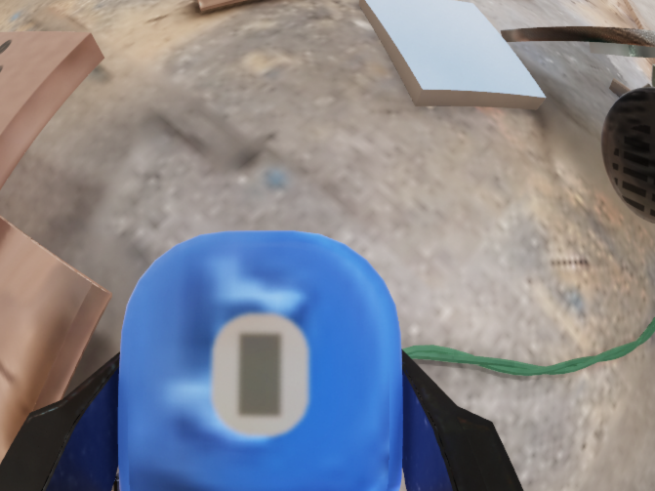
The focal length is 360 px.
Fingertips to the green cord located at x=572, y=363: how far?
Answer: 20.1cm.
Would you say the brown wooden plank located at x=2, y=119 is left or right of the gripper?
Answer: Left.
Along the tool's pointing axis, how far past the tip is the brown wooden plank located at x=2, y=119?
Answer: 6.1cm.
How far ahead along the tool axis is the white square panel located at x=464, y=47 from the TCP?
Answer: 21.6cm.
What would it take, sideways and vertically, for the arm to point at the white square panel located at x=464, y=47?
Answer: Right 14.5cm, then up 11.5cm.
